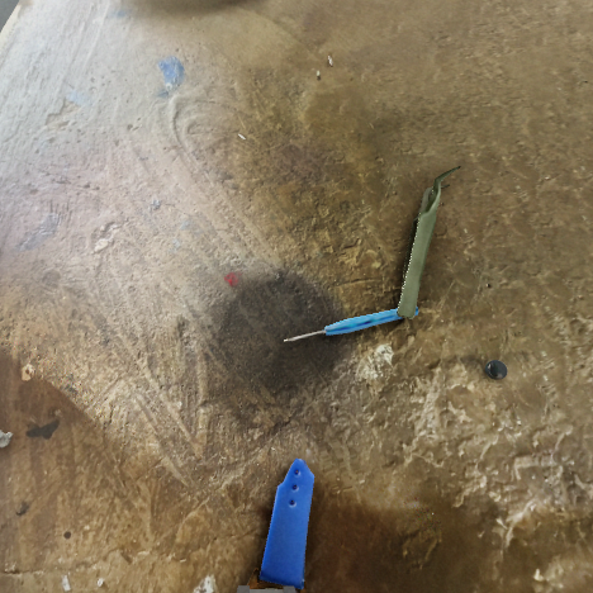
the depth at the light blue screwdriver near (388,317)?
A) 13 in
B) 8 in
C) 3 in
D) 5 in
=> B) 8 in
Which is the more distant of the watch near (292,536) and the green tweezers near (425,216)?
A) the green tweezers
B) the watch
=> A) the green tweezers
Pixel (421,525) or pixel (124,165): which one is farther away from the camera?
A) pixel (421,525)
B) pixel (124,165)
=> B) pixel (124,165)
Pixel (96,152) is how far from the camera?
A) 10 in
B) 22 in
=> A) 10 in
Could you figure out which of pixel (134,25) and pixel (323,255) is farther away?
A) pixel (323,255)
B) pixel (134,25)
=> B) pixel (134,25)
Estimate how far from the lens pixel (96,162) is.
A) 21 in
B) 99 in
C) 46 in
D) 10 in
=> D) 10 in
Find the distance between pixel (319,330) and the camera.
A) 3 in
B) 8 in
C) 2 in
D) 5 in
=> B) 8 in
